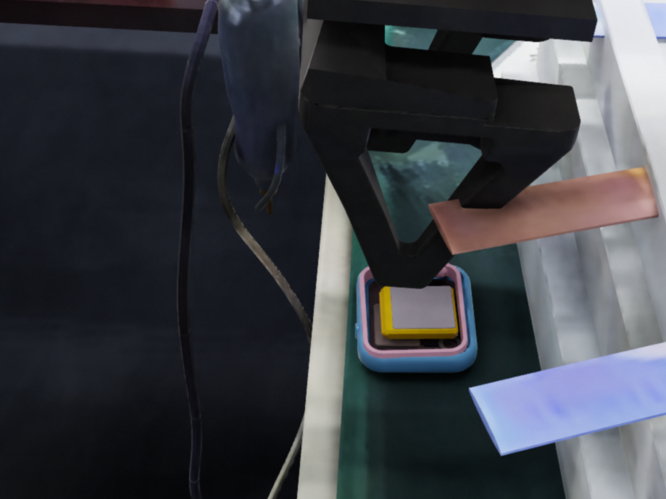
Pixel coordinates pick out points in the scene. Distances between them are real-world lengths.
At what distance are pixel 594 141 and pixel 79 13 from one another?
0.312m

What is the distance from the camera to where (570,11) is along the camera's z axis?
295 millimetres

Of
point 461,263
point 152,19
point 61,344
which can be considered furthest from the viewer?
point 61,344

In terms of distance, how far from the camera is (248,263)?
156.9cm

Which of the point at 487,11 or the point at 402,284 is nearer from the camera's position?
the point at 487,11

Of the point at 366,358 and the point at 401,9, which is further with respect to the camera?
the point at 366,358

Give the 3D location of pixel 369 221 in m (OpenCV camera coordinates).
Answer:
(0.010, -0.007, 0.349)

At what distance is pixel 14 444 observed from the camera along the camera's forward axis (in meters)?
1.362

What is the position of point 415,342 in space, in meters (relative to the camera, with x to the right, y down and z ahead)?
(0.027, 0.031, 0.432)

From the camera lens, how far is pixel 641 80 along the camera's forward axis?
0.380m

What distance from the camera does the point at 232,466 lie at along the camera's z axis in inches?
52.80

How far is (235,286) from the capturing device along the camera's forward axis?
154.0 cm

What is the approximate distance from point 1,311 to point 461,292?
1.148m

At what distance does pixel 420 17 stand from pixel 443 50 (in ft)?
0.338

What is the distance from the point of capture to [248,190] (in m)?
1.673

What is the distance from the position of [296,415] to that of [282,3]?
3.045ft

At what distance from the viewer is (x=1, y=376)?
1.433 m

